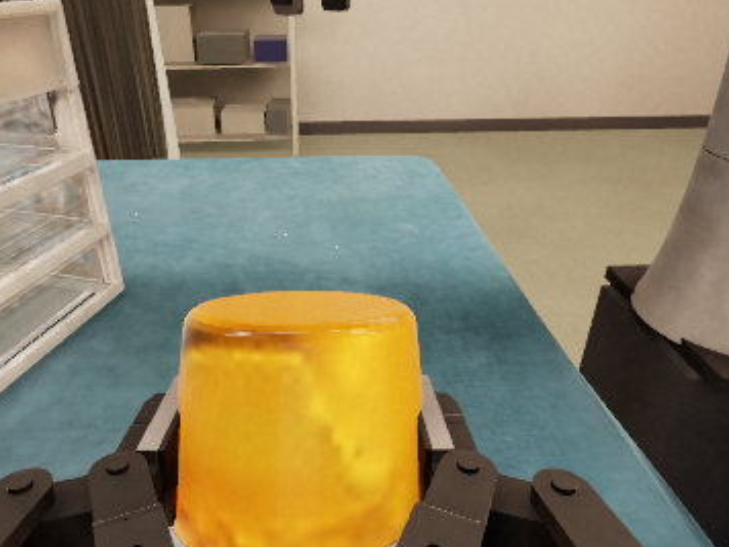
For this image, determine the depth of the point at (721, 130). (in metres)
Roughly 0.411 m from the viewpoint.
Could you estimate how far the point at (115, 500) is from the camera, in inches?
4.2 in or so.
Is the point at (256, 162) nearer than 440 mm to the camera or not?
No
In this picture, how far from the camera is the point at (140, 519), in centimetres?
Roughly 9.6 cm from the viewpoint.
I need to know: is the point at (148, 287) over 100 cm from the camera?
No
